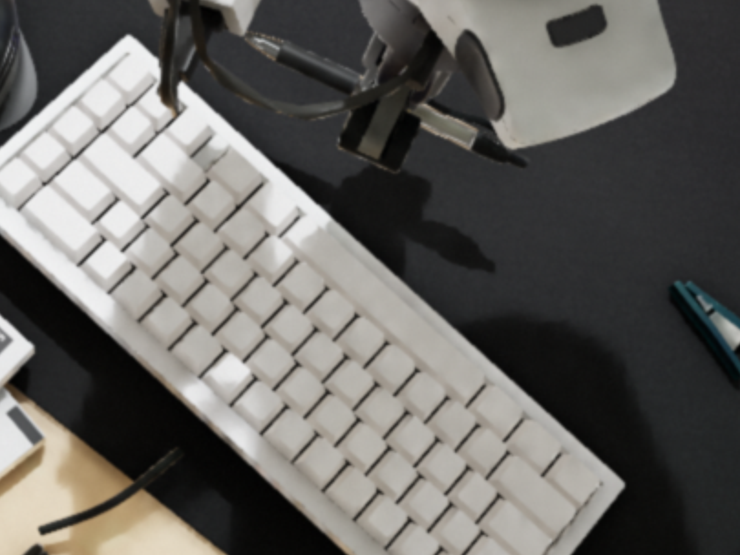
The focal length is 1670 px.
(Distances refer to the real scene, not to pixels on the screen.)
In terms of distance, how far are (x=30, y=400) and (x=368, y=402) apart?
158 millimetres

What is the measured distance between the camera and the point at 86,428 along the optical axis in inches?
30.39

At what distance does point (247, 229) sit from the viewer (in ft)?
2.542

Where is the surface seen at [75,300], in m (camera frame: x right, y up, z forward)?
(-0.134, -0.010, 0.758)

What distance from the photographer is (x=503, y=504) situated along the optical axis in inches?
30.08

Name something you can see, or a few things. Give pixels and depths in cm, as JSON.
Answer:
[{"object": "white keyboard", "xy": [326, 402], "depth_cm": 75.9}]

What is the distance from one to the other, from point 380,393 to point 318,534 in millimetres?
74

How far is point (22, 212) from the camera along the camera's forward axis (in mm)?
757

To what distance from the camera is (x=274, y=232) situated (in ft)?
2.575

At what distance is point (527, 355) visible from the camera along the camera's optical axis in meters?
0.818

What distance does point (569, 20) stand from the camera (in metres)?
0.558

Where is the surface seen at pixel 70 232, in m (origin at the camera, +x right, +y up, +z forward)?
(-0.136, 0.020, 0.750)

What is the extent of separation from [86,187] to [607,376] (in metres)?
0.269

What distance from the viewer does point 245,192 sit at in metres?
0.787

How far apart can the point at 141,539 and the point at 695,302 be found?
0.962 feet
